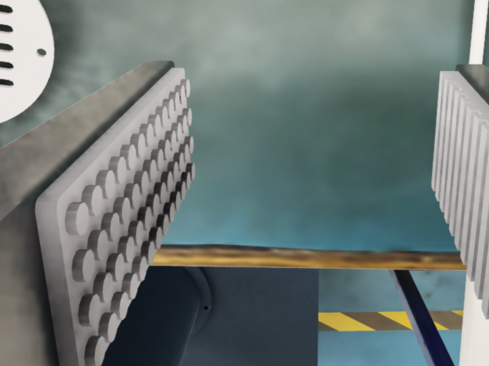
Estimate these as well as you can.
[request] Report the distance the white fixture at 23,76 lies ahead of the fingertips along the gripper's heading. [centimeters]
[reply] Close to 13.7 cm.
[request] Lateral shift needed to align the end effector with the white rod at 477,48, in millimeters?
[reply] Roughly 65 mm right for the white rod at 477,48.
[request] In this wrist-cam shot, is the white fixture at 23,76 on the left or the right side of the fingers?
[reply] It's left for the white fixture at 23,76.
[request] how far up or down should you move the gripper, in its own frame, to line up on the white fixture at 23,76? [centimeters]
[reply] In the end effector's frame, the vertical correction needed to align with the white fixture at 23,76 is 2.5 cm down.
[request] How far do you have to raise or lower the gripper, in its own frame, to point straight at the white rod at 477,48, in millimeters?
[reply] The up/down move of the end effector in its own frame that lines it up with the white rod at 477,48 is 14 mm down.
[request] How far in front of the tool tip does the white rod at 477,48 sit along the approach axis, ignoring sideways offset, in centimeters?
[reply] Around 14.3 cm forward.
